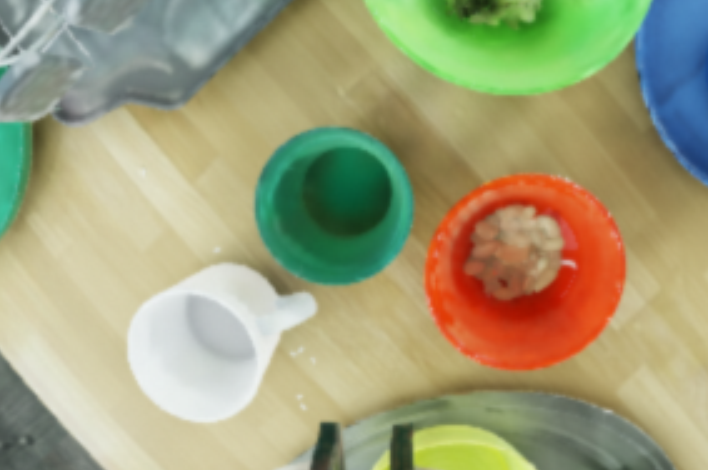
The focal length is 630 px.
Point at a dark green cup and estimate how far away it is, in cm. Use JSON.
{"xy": [338, 223], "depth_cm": 37.2}
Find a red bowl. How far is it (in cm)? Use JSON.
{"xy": [504, 331], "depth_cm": 35.4}
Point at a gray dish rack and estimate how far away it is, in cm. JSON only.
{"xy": [33, 96], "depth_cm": 26.6}
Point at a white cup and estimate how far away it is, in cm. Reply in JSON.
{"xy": [211, 351], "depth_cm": 37.7}
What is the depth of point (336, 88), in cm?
37.0
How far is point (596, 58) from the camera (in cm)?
30.4
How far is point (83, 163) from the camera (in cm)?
37.6
